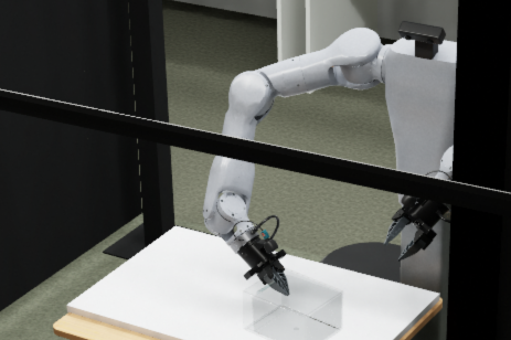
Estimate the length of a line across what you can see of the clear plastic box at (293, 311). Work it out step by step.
Real size ≈ 25.9 cm
Endpoints: (242, 290), (340, 330)
Apparent size = sqrt((340 - 242)^2 + (330 - 290)^2) = 106 px
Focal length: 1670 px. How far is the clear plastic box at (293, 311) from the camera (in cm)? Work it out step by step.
Depth = focal length * real size / apparent size = 1670 * 25.9 / 106 = 408.0 cm
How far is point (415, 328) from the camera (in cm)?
411.9
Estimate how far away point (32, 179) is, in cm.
552.1
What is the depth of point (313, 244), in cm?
596.9
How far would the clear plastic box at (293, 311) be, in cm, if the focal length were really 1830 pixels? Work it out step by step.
Depth = focal length * real size / apparent size = 1830 * 25.9 / 106 = 447.1 cm
